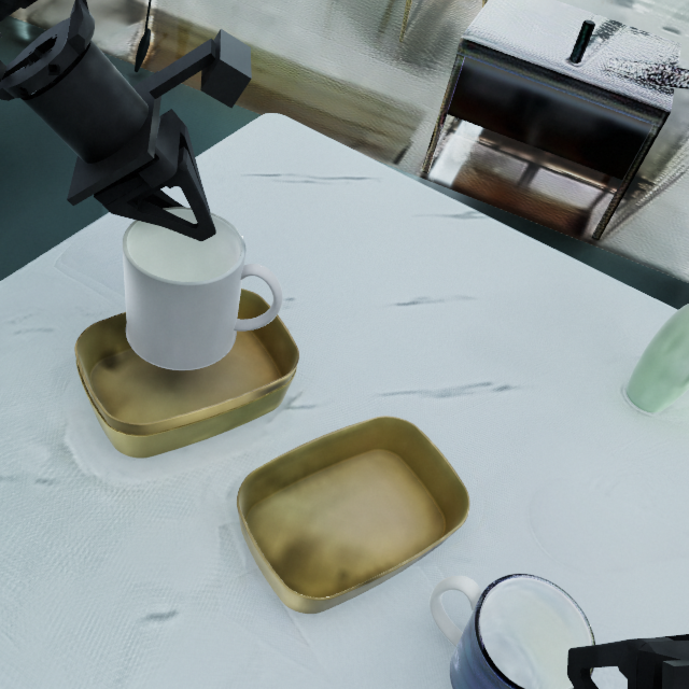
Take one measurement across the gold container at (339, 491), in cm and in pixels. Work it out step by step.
Physical size ≈ 12.5 cm
Edges: (315, 438), (388, 578)
Apparent size = √((388 - 315)² + (578 - 438)²) = 158 px
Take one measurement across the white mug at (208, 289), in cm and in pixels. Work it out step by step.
Physical size ≈ 11.1 cm
Edges: (125, 298), (279, 283)
Apparent size = √((279 - 125)² + (298 - 283)²) = 155 px
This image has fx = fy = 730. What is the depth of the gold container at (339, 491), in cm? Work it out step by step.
Depth = focal length · physical size / apparent size = 730 · 12.5 / 158 = 57.8 cm
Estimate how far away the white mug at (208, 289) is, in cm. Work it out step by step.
Depth = focal length · physical size / apparent size = 730 · 11.1 / 155 = 52.3 cm
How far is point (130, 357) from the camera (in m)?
0.633
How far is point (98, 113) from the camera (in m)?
0.453
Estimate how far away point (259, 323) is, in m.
0.561
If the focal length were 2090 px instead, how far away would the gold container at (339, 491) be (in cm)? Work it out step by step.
Depth = focal length · physical size / apparent size = 2090 · 12.5 / 158 = 165.3 cm
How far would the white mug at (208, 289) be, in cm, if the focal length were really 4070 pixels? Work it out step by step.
Depth = focal length · physical size / apparent size = 4070 · 11.1 / 155 = 291.5 cm
